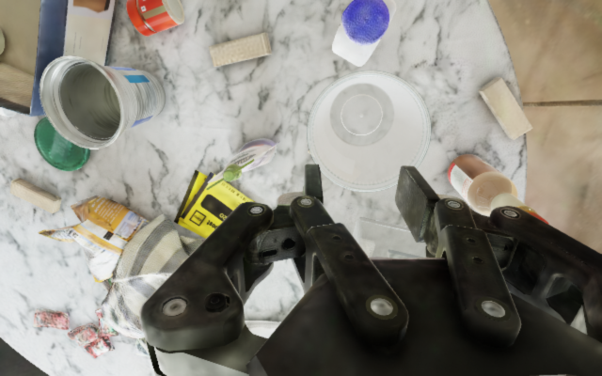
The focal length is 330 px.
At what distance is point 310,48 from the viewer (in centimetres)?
42.5

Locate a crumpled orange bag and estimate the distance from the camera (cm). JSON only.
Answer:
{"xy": [95, 226], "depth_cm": 48.1}

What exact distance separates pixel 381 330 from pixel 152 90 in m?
0.446

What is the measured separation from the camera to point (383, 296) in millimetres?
76

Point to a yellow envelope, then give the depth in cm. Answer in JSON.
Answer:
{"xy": [196, 179], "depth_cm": 50.8}

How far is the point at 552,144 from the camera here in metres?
1.122

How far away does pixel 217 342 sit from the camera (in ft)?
0.254

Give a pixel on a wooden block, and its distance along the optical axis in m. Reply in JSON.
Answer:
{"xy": [20, 185], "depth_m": 0.537}

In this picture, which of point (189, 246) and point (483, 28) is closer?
point (483, 28)

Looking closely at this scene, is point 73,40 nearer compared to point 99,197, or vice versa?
point 73,40

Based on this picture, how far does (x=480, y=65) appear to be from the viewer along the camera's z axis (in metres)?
0.407

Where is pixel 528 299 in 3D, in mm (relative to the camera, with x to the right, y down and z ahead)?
(78, 38, 115)

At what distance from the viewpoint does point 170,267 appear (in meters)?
0.489

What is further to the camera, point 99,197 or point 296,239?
point 99,197

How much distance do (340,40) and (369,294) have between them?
0.292 m

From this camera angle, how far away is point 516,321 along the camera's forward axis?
72mm

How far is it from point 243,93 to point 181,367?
1.370 ft

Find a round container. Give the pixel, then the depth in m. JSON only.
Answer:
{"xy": [122, 104], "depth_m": 0.359}

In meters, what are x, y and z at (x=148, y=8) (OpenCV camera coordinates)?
(-0.180, -0.211, 0.391)

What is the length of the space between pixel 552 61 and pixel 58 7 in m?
1.266

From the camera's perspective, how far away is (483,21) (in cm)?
39.1
